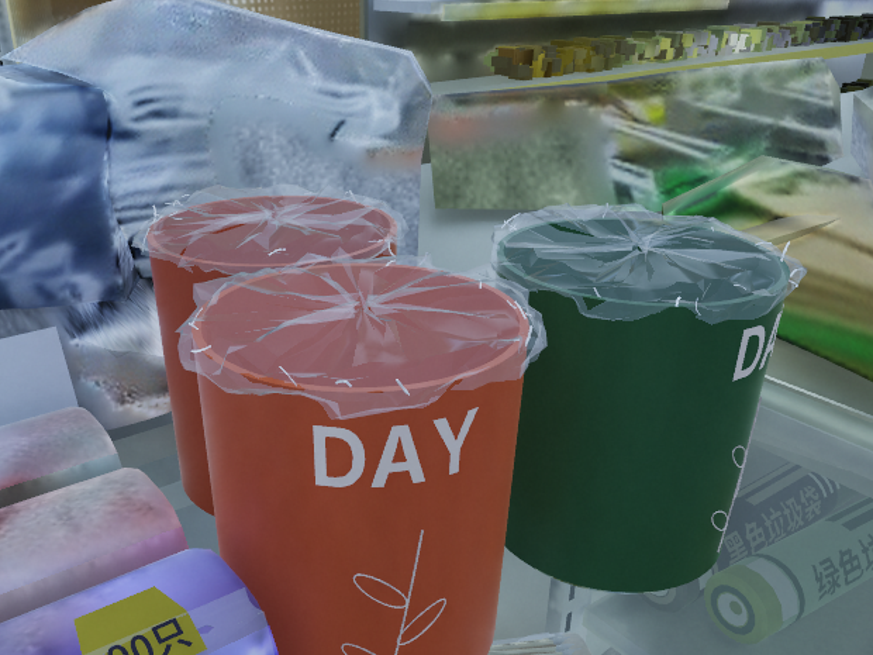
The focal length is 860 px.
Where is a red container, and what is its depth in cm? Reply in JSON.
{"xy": [317, 486], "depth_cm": 17.5}
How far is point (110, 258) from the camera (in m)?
0.344
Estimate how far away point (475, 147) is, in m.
0.683
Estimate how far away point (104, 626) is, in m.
0.174
